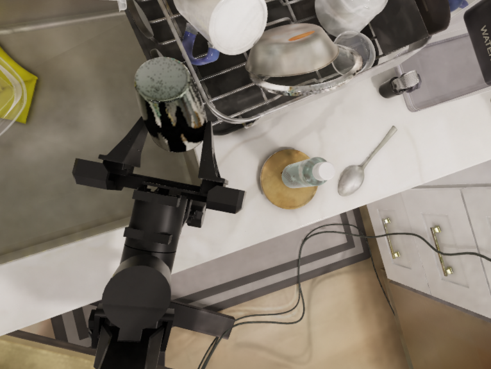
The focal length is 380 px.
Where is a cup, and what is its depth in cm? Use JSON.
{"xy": [170, 118], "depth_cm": 37.6}
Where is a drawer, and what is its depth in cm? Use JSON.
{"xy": [404, 257], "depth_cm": 137.7}
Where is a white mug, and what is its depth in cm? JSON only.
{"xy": [236, 7], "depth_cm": 43.2}
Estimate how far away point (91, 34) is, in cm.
73.9
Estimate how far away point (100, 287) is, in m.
0.505
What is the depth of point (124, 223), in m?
0.613
